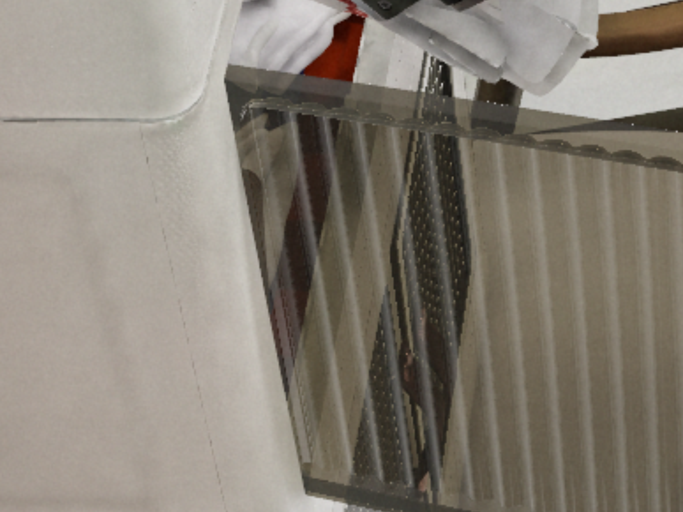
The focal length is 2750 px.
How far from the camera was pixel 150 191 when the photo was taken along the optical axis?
855mm

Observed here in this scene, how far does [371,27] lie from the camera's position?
1.20 m

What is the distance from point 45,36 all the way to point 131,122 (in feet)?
0.13

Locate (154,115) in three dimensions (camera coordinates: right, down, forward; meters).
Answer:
(-0.057, -0.042, 0.832)

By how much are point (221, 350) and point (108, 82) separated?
0.12 meters

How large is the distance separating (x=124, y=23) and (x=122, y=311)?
0.12 meters

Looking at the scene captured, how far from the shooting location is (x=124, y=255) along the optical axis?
2.876 ft

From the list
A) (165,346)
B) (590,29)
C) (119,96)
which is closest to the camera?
(119,96)

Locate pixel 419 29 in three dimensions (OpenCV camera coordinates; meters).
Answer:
(0.031, -0.089, 1.081)

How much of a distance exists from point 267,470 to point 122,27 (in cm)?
20.6

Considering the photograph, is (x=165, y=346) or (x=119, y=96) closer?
(x=119, y=96)

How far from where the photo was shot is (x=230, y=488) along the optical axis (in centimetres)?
95.3

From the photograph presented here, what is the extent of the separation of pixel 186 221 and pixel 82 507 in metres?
0.16

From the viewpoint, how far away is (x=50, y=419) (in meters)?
0.94

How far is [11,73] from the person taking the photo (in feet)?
2.71

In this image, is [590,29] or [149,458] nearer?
[149,458]

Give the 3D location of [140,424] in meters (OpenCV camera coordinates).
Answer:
(-0.069, 0.057, 0.936)

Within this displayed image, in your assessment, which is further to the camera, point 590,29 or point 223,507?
point 590,29

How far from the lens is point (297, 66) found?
3.856 feet

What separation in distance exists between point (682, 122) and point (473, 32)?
0.88 meters

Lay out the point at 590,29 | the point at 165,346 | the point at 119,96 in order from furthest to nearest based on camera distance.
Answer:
1. the point at 590,29
2. the point at 165,346
3. the point at 119,96

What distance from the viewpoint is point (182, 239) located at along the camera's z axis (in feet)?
2.85

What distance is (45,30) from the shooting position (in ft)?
2.67
